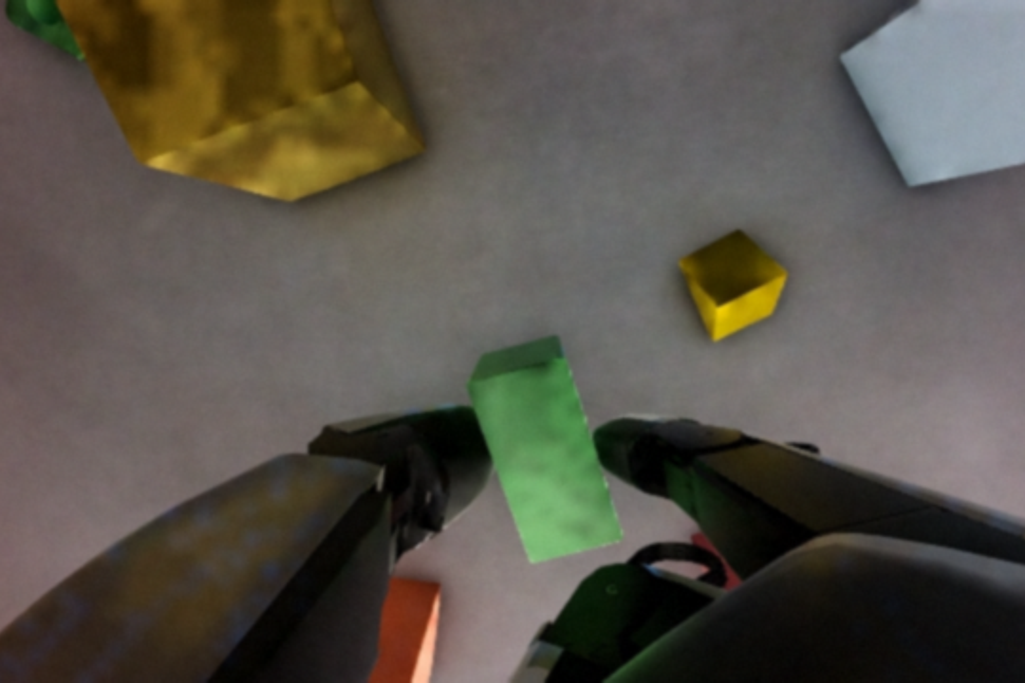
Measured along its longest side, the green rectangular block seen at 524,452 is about 0.06 m.
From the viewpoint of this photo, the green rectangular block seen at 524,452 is 0.10 m away.
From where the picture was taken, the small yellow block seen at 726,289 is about 0.14 m away.
